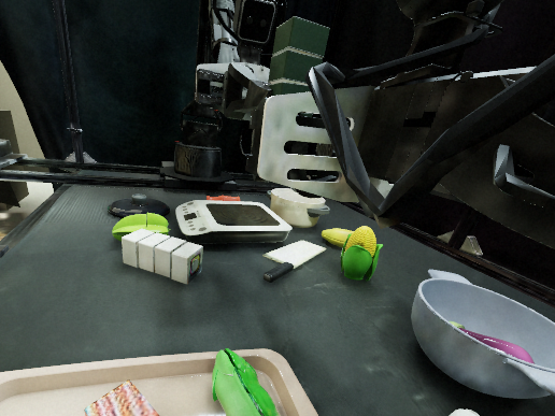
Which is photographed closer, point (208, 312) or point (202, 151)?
point (208, 312)

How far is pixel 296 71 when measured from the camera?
263 millimetres

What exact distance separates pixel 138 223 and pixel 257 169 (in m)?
0.277

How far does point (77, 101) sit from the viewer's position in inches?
27.26

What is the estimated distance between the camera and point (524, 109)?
0.036 m

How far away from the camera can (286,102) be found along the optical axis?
5.75 inches

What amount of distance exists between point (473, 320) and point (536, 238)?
27.3 cm

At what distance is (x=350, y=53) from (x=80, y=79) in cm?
76.6

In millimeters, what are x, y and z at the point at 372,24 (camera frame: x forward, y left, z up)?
(824, -231, 470)

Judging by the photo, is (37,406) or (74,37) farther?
(74,37)

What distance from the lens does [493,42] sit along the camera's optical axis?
0.566 m

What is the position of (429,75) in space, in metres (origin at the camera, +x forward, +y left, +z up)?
(0.138, -0.064, 0.056)

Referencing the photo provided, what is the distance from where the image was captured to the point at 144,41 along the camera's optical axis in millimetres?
743

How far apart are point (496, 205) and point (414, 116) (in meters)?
0.062

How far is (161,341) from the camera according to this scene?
0.201m

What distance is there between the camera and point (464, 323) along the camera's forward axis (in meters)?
0.296

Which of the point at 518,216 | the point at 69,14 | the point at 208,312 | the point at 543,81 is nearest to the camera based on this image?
the point at 543,81
